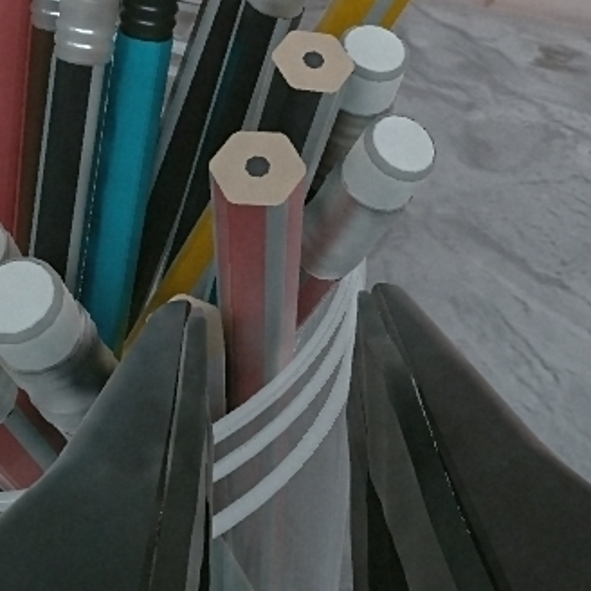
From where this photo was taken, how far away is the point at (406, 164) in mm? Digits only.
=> 102
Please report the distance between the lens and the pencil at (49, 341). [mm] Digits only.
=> 86
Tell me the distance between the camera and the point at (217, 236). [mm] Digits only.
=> 100
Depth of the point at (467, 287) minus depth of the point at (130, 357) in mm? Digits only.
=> 253
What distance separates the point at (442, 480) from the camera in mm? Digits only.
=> 67
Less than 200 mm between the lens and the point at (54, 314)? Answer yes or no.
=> Yes
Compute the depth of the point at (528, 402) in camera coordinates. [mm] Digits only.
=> 311
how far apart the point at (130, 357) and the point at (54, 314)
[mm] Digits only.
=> 7
